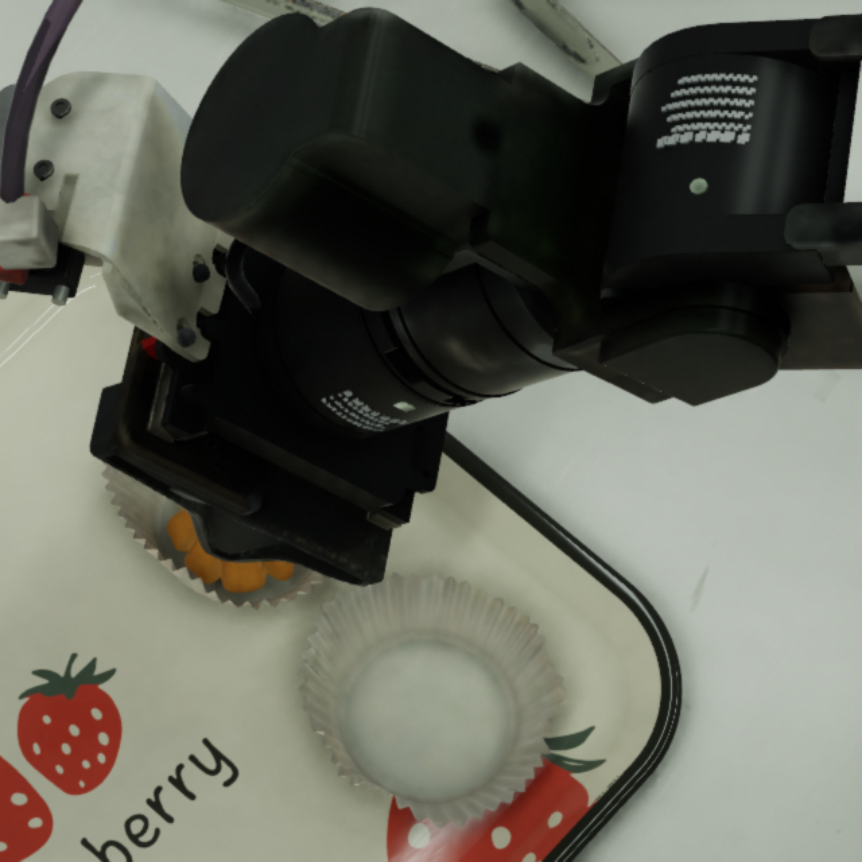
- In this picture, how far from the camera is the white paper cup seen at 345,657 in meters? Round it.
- 1.07 metres
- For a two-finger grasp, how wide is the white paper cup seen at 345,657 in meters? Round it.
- 0.08 metres
